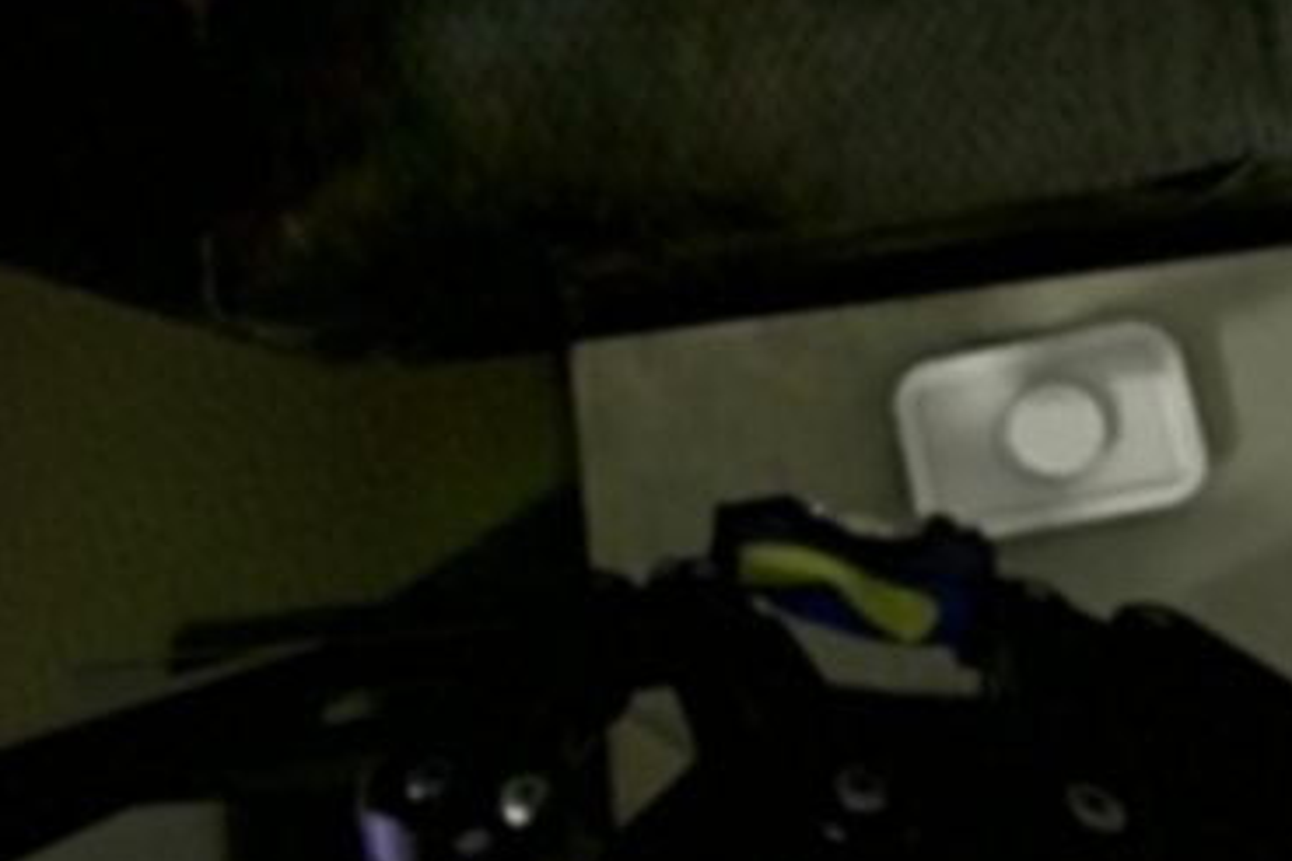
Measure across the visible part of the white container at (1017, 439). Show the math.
Real size ≈ 16.0 cm
Edge pixels: (907, 462), (1193, 403)
Apparent size = sqrt((1193 - 907)^2 + (462 - 403)^2) = 292 px
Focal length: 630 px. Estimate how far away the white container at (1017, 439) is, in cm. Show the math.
Depth = focal length * real size / apparent size = 630 * 16.0 / 292 = 34.5 cm
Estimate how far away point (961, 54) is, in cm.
45.2
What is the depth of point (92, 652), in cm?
93.0
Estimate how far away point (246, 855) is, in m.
0.562
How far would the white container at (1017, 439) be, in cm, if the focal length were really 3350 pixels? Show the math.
Depth = focal length * real size / apparent size = 3350 * 16.0 / 292 = 183.6 cm
